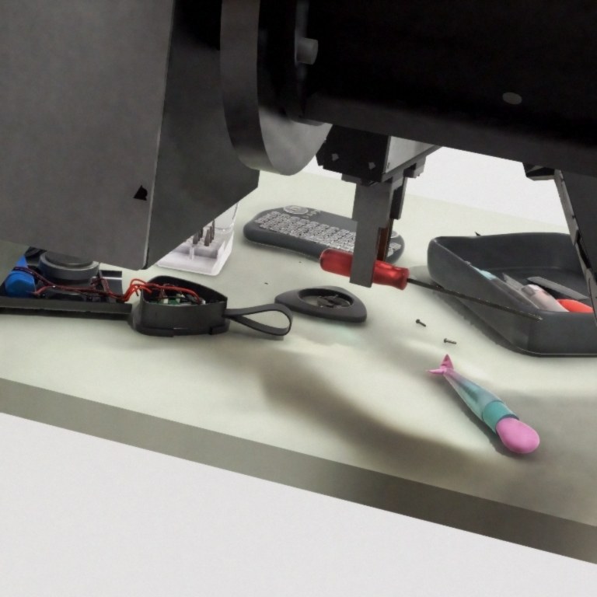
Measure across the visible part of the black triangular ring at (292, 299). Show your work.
Actual size ≈ 7.1 cm
Opposite edges: (279, 293), (366, 308)
Size in pixels = √((366 − 279)² + (308 − 293)²) = 88 px
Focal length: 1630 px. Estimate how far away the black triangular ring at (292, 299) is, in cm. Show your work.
Distance from the camera = focal length × actual size ÷ size in pixels = 1630 × 7.1 ÷ 88 = 131.5 cm
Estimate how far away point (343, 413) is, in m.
1.111
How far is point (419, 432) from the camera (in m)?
1.099
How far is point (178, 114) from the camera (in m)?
0.679
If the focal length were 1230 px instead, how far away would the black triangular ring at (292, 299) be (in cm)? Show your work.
Distance from the camera = focal length × actual size ÷ size in pixels = 1230 × 7.1 ÷ 88 = 99.2 cm
